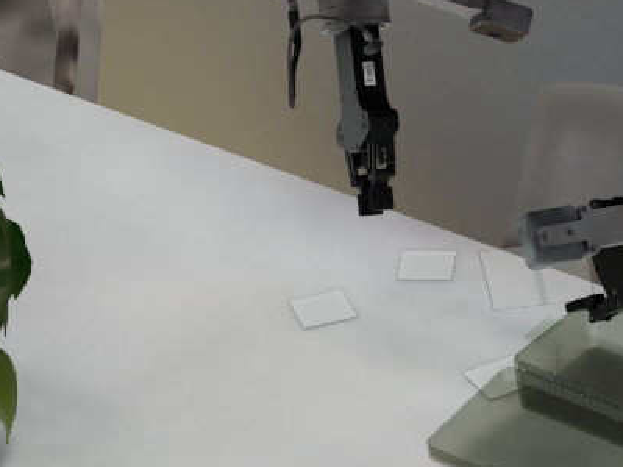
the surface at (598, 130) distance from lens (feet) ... 9.9
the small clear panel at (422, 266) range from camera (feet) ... 9.9
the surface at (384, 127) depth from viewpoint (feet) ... 9.0
